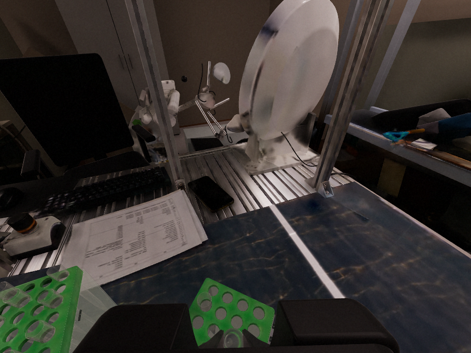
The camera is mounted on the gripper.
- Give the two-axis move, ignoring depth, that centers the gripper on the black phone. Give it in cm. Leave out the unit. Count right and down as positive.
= (-5.0, -0.8)
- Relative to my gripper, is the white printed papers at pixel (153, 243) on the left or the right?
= left
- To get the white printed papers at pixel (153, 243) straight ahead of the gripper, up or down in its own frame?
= down
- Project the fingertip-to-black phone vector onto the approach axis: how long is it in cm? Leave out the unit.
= 42.4
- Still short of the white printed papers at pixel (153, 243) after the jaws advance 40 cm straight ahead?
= no
